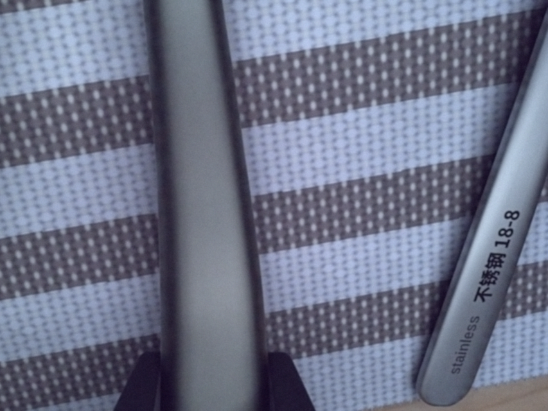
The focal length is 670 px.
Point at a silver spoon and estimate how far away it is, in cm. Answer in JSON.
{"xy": [503, 224], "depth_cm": 11.1}
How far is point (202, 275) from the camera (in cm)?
9.1
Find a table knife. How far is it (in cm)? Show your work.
Location: (220, 378)
Edge pixels: (158, 207), (251, 203)
Apparent size = √((251 − 158)² + (207 − 203)²) = 93 px
True size ≈ 1.3 cm
Depth = focal length × true size / apparent size = 670 × 1.3 / 93 = 9.4 cm
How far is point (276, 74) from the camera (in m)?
0.105
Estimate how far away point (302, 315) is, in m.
0.121
